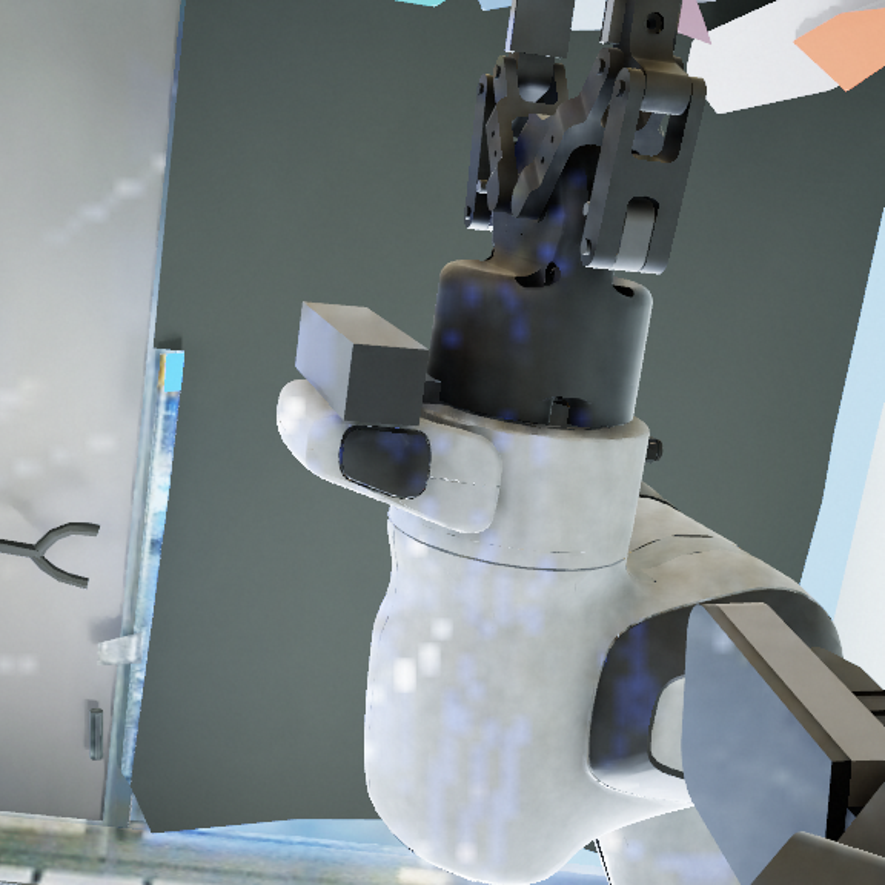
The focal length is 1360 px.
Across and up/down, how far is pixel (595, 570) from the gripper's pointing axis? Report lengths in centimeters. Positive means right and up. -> [11.0, -9.8]
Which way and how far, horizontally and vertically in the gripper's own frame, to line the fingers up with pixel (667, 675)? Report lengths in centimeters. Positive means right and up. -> [13.5, -13.4]
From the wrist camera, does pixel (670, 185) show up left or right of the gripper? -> right
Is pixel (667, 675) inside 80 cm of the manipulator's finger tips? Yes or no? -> yes
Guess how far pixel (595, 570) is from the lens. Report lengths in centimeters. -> 47.0
